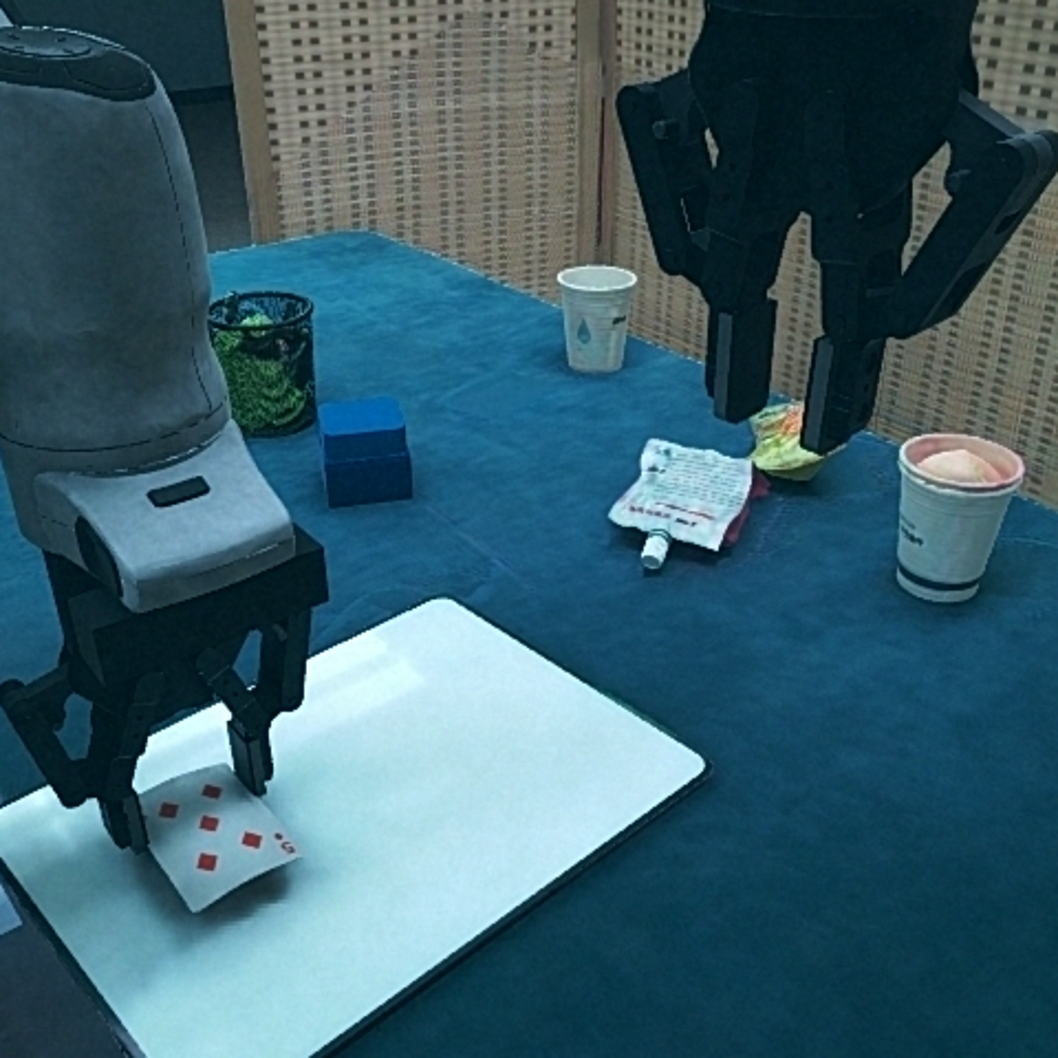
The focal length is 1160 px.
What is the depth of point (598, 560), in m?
0.796
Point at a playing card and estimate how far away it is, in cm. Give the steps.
Location: (190, 843)
Edge pixels: (156, 858), (262, 803)
Apparent span = sqrt((262 - 156)^2 + (858 - 803)^2) = 119 px
Real span ≈ 5.4 cm
Distance from the camera = focal length * real span / apparent span = 1160 * 5.4 / 119 = 52.6 cm
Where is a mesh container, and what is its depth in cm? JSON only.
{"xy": [289, 322], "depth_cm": 92.6}
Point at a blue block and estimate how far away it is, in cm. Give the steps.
Location: (373, 455)
Edge pixels: (358, 399), (370, 502)
Apparent span = sqrt((370 - 358)^2 + (502 - 399)^2) = 104 px
Real span ≈ 8.2 cm
Distance from the camera = focal length * real span / apparent span = 1160 * 8.2 / 104 = 91.5 cm
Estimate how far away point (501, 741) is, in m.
0.624
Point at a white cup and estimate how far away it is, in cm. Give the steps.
Location: (609, 294)
Edge pixels: (597, 267), (597, 374)
Apparent span = 374 - 267 = 107 px
Real span ≈ 10.4 cm
Distance from the camera = focal length * real span / apparent span = 1160 * 10.4 / 107 = 112.7 cm
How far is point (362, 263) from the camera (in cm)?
139.3
